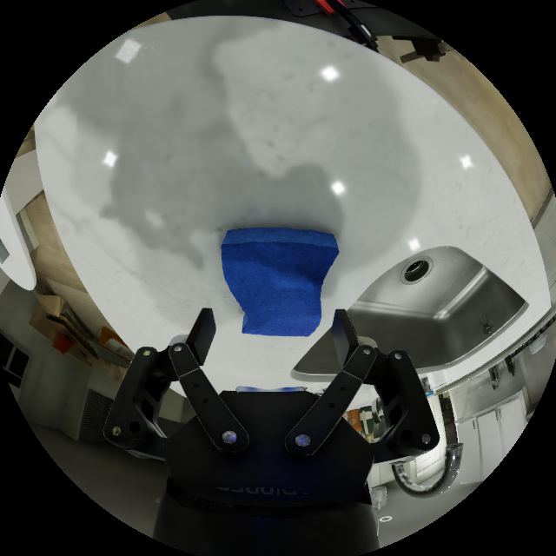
**Question:** What's the spatial distance between the blue sponge near (274, 282) and the point at (234, 223), in centimetres? Format: JSON
**Answer:** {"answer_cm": 5.0}

**Question:** What's the length of the vector from the point at (323, 237) to the faucet near (399, 468), in centimetres? Format: JSON
**Answer:** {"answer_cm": 66.7}

**Question:** How much further away from here is the faucet near (399, 468) than the blue sponge near (274, 282), in centimetres? Format: JSON
**Answer:** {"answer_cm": 16.0}

**Question:** I need to know which is nearer the camera, the point at (239, 307) or the point at (323, 237). Format: JSON
**Answer:** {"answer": "point at (323, 237)"}

**Question:** The point at (234, 223) vs the point at (155, 300): is the first one nearer the camera? Format: JSON
**Answer:** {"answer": true}

**Question:** Ranking the point at (295, 303) and the point at (439, 283) by distance from the camera, which comes out farther? Format: JSON
**Answer:** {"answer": "point at (439, 283)"}

